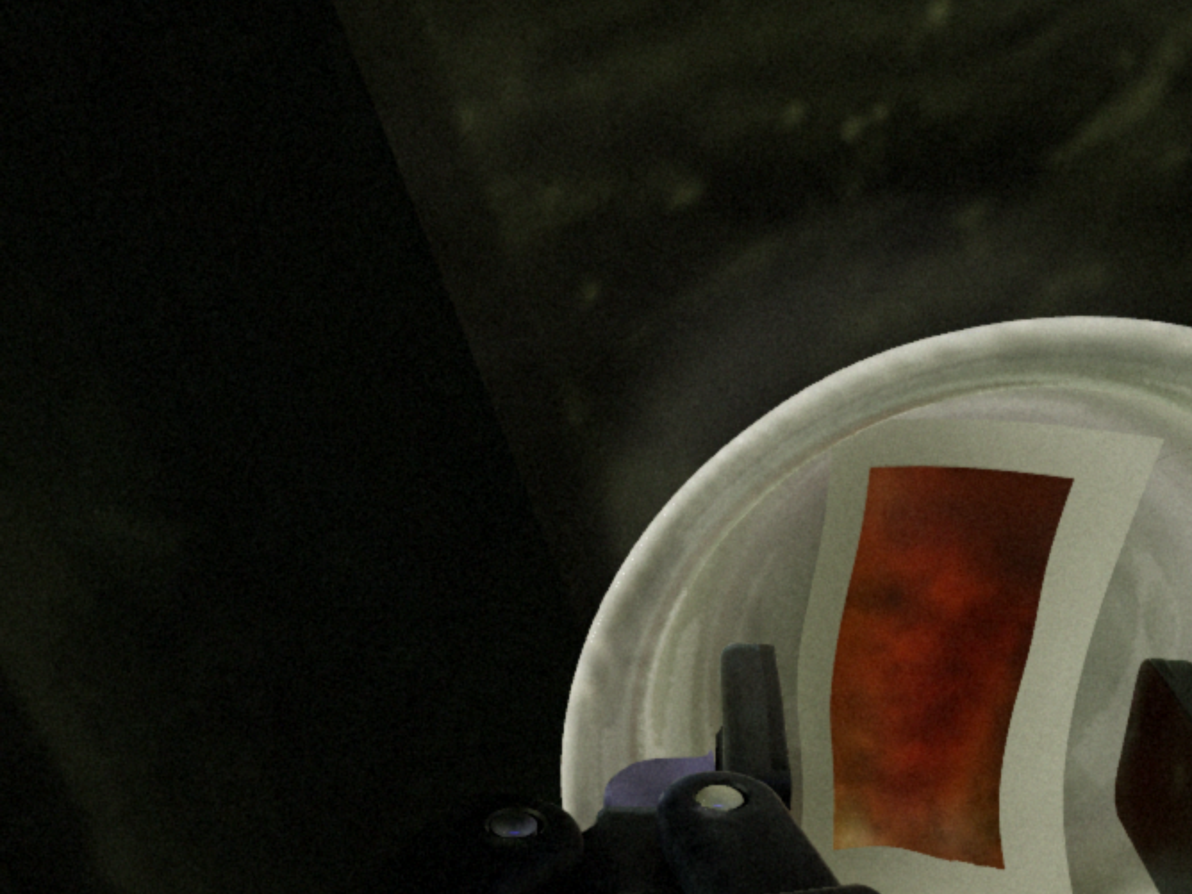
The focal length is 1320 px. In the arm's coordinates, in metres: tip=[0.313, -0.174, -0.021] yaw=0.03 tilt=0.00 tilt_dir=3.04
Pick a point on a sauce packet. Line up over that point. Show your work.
Sauce packet: pixel (975, 641)
Spot straight below the gripper: (913, 624)
Error right in the picture ≈ 0.009 m
Error up in the picture ≈ -0.003 m
Picture right, in the arm's axes = (cos(yaw), sin(yaw)) = (cos(0.03), sin(0.03)) = (1.000, 0.030)
Picture up, in the arm's axes = (-sin(yaw), cos(yaw)) = (-0.030, 1.000)
Move = error right * picture right + error up * picture up = 0.009 * (1.000, 0.030) + (-0.003) * (-0.030, 1.000) = (0.009, -0.003) m
Target = tip + move = (0.313, -0.174) + (0.009, -0.003) = (0.322, -0.177) m
Length of the move = sqrt(0.009^2 + (-0.003)^2) = 0.009 m
Lined up to begin with (within 0.02 m)? 0.009 < 0.02, so yes
